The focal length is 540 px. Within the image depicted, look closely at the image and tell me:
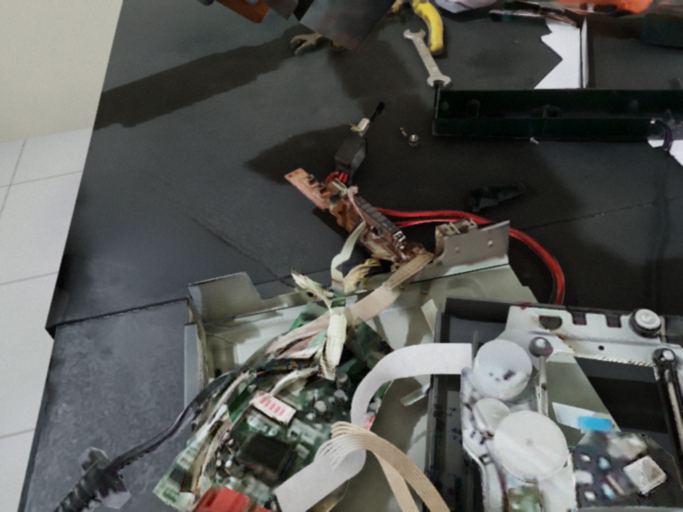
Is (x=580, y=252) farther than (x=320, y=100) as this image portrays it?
No

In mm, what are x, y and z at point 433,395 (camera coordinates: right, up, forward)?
(38, -57, 224)

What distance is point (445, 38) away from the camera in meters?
0.544

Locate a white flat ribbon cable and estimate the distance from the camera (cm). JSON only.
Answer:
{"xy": [459, 356], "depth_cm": 22.3}

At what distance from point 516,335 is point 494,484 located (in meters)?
0.062

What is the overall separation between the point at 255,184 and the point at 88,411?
0.630ft

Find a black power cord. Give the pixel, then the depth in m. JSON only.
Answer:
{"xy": [102, 477], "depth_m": 0.196}

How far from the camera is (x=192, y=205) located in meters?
0.389

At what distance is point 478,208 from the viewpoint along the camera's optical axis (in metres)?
0.359

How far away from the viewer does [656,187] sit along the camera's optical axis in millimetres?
364

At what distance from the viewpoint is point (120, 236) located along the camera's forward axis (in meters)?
0.372

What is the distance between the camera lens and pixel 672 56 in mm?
484

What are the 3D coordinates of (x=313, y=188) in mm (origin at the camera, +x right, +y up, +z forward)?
(-18, 43, 349)

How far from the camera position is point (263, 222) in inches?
14.58

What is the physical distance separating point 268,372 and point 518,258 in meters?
0.170

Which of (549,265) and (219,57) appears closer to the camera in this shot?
(549,265)

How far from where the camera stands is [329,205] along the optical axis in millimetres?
339

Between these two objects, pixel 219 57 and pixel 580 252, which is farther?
pixel 219 57

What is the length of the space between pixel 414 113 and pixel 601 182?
157 millimetres
